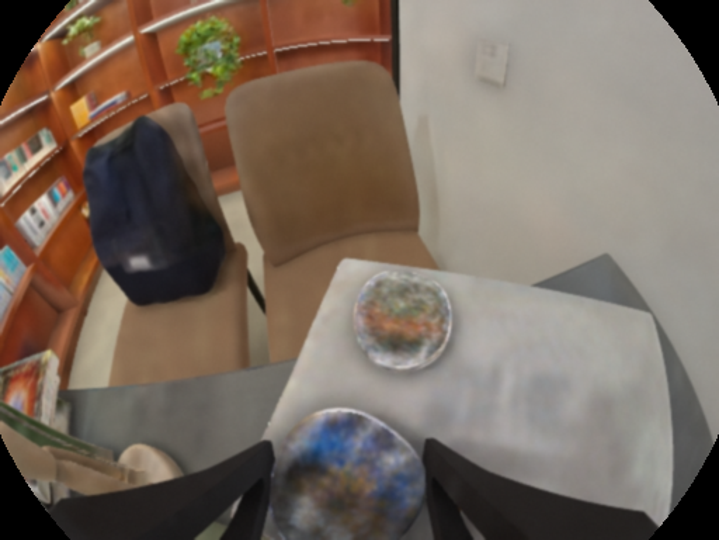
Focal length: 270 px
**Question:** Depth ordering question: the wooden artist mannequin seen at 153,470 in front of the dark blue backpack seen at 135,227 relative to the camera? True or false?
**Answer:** True

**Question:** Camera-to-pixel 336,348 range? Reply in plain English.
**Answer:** Pixel 336,348 has a depth from the camera of 123 mm.

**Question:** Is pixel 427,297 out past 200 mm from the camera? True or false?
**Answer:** False

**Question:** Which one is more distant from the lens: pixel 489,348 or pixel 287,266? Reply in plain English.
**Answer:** Looking at pixel 489,348 and pixel 287,266, the one further back is pixel 287,266.

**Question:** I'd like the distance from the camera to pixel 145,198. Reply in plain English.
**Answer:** Measured from the camera, pixel 145,198 is 443 mm away.

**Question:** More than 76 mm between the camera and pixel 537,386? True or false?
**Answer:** True

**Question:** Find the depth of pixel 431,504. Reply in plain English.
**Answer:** In this image, the depth of pixel 431,504 is roughly 62 mm.

